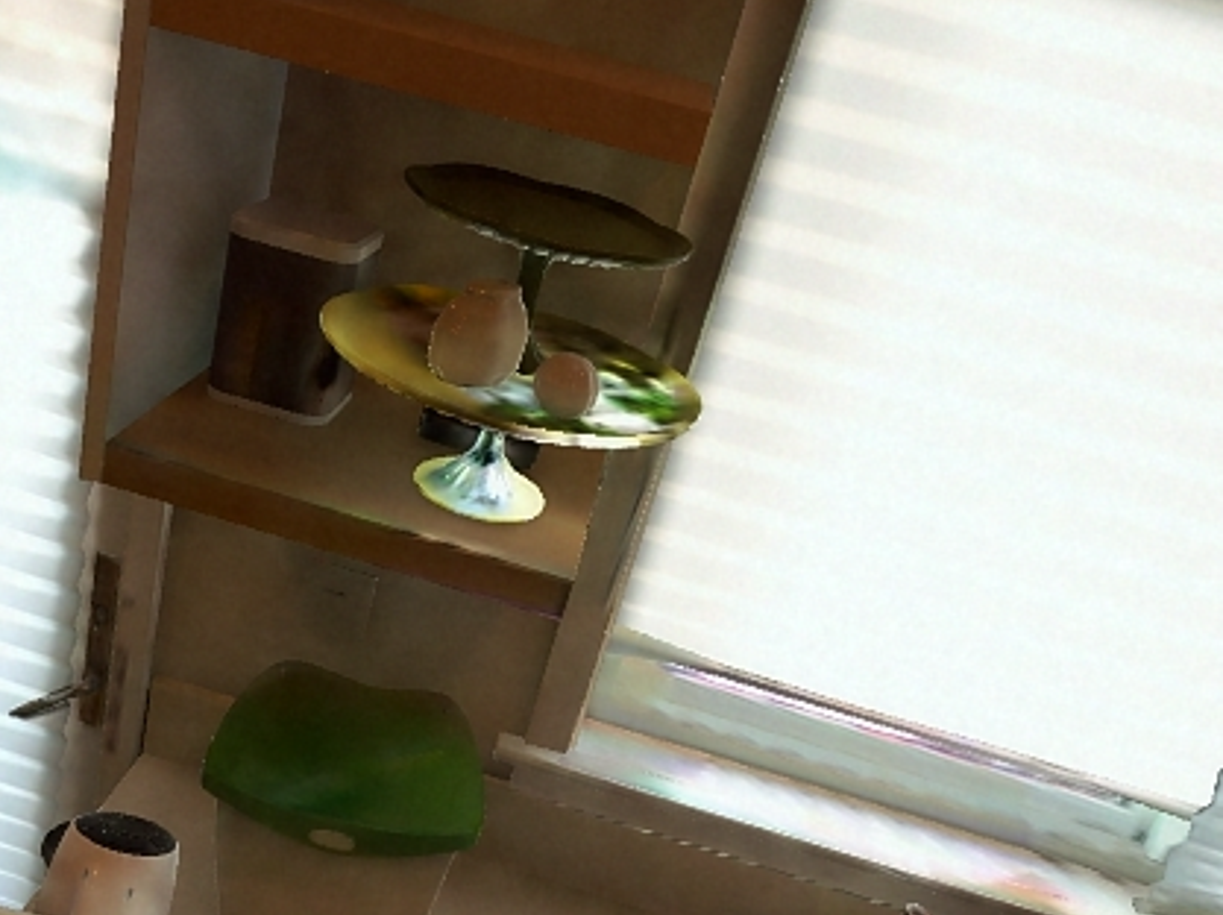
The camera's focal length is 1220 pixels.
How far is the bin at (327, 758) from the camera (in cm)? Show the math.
Real span ≈ 23.8 cm
Edge pixels: (208, 792), (460, 850)
Span in the image = sqrt((460 - 208)^2 + (850 - 792)^2) = 259 px
Distance from the camera = focal length * real span / span in the image = 1220 * 23.8 / 259 = 112.1 cm
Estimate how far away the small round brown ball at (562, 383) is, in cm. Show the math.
Real span ≈ 5.1 cm
Edge pixels: (536, 370), (597, 401)
Span in the image = sqrt((597 - 536)^2 + (401 - 370)^2) = 68 px
Distance from the camera = focal length * real span / span in the image = 1220 * 5.1 / 68 = 91.5 cm
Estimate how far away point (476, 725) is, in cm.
137.9
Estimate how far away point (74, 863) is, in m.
0.778
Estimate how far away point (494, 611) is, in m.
1.318
